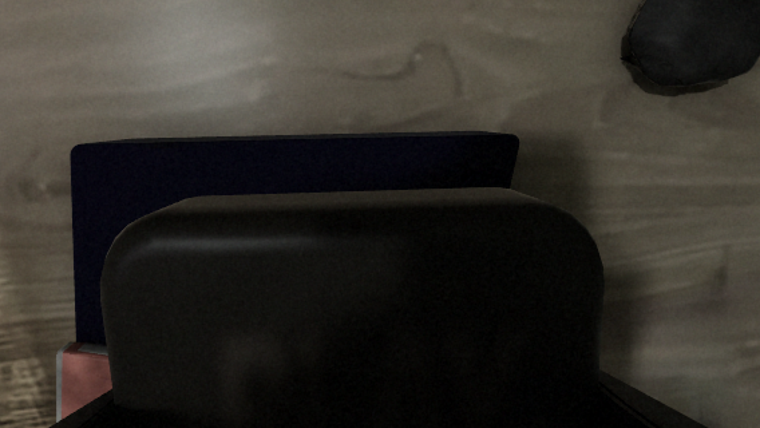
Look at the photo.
What is the remaining forward travel for the fingers to reach the dark rounded disc? Say it as you would aloud.
five inches
up/down in my cam frame to face the dark rounded disc
up
sideways move needed to align with the dark rounded disc? Say it as you would aloud.
right by five inches
